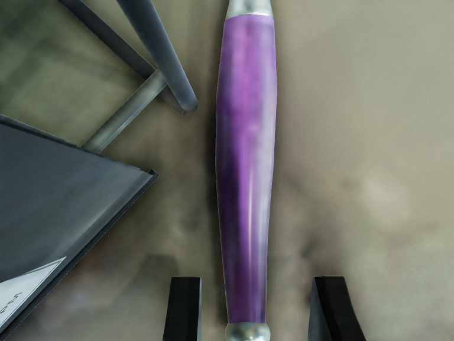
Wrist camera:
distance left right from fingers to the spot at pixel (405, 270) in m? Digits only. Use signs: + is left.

-0.040

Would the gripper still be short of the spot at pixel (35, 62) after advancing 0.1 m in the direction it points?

no

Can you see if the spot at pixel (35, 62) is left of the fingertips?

yes

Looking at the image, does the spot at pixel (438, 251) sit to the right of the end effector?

yes

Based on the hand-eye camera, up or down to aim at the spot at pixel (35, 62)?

up

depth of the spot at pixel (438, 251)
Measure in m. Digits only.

0.136

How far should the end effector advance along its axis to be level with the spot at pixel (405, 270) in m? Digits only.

0.014

